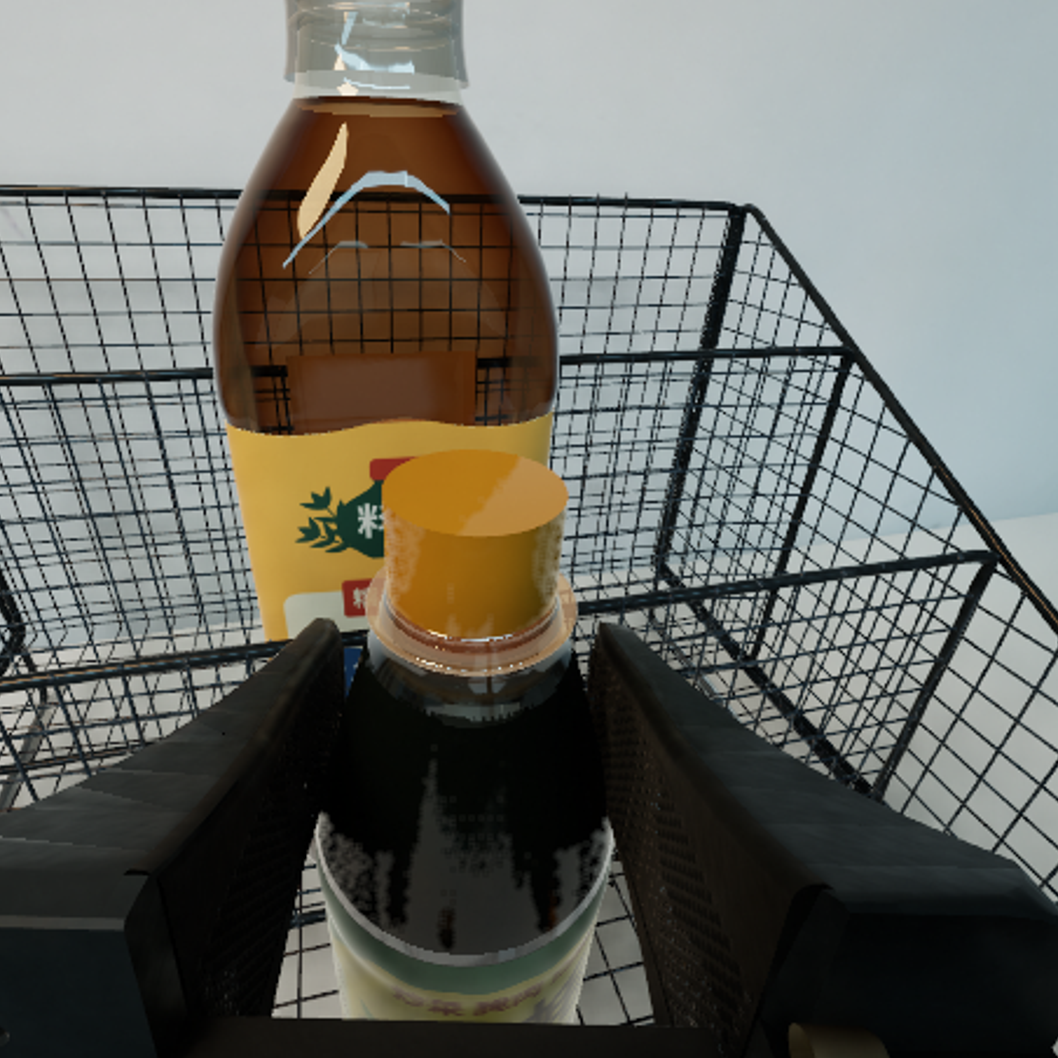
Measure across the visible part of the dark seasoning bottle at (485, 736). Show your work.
Real size ≈ 4.2 cm
Endpoints: (335, 736), (596, 736)
Size in pixels = 596 − 335 = 261 px
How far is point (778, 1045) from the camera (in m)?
0.051
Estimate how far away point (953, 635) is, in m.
0.186
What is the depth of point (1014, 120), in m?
0.331
